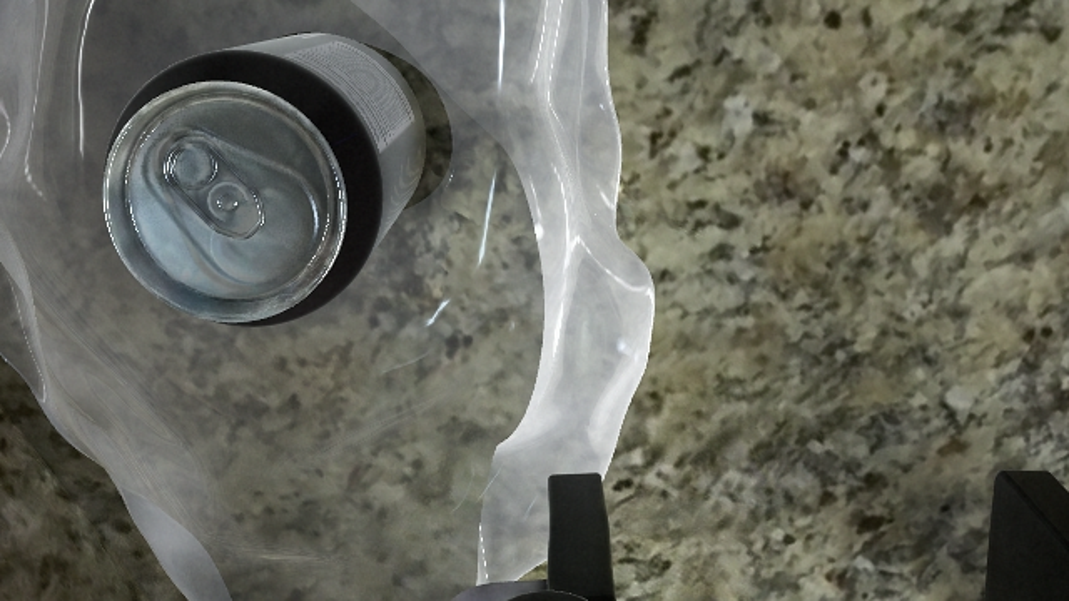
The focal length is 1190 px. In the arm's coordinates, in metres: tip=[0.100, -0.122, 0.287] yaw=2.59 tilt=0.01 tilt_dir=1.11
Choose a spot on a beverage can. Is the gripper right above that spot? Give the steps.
Beverage can: at (299, 156)
Spot straight below the gripper: (656, 217)
Offset right in the picture: about -0.089 m
Offset up in the picture: about 0.038 m
Picture right, in the arm's axes = (cos(yaw), sin(yaw)) = (cos(2.59), sin(2.59)) = (-0.852, 0.524)
Picture up, in the arm's axes = (-sin(yaw), cos(yaw)) = (-0.524, -0.852)
Move = offset right * picture right + offset up * picture up = -0.089 * (-0.852, 0.524) + 0.038 * (-0.524, -0.852) = (0.056, -0.079) m
Target = tip + move = (0.100, -0.122) + (0.056, -0.079) = (0.156, -0.201) m
Distance to move = sqrt(0.056^2 + (-0.079)^2) = 0.097 m
Lined up (within 0.02 m)? 0.097 >= 0.02, so no
